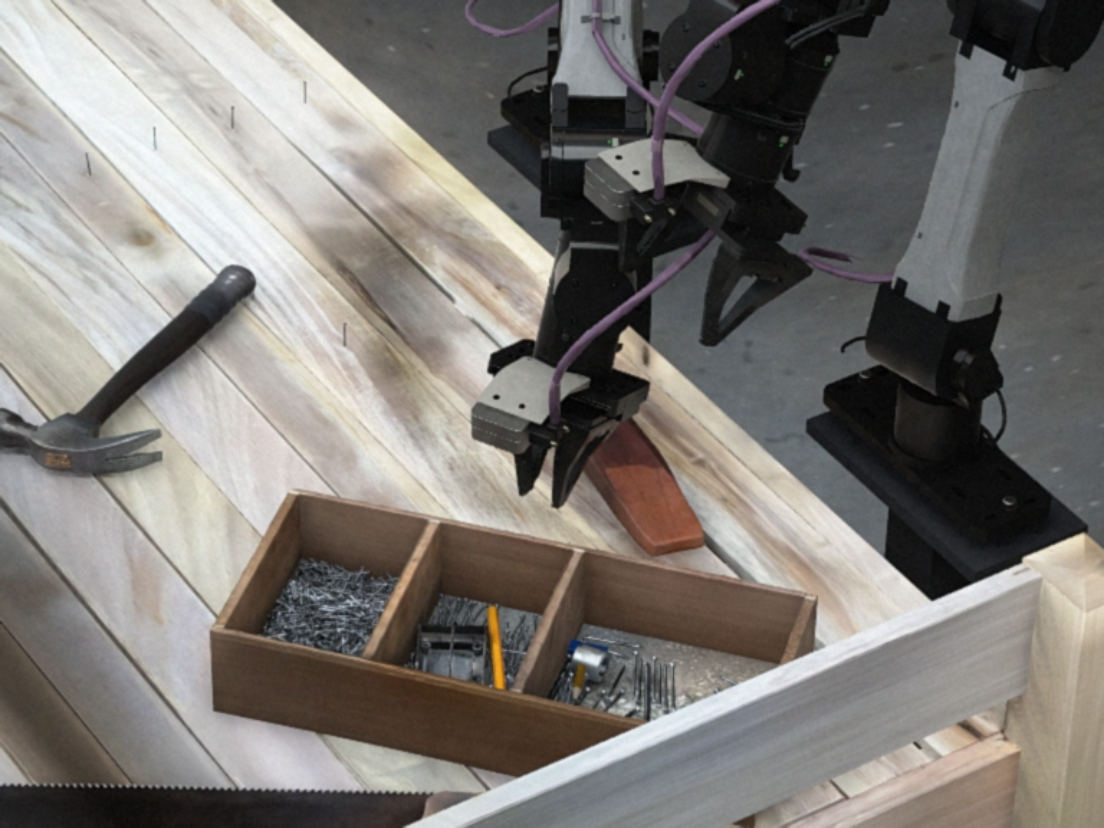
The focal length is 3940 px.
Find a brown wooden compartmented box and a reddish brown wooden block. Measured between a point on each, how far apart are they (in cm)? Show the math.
Brown wooden compartmented box: pixel (677, 633), depth: about 275.0 cm
Reddish brown wooden block: pixel (611, 469), depth: about 288.3 cm
Offset in the image plane: about 12.1 cm
Depth offset = 288.3 - 275.0 = 13.3 cm
Total distance = sqrt(offset in the image plane^2 + depth offset^2) = sqrt(12.1^2 + 13.3^2) = 18.0 cm
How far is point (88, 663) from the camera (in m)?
2.735
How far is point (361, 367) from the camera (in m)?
3.013
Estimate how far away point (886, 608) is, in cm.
279.6
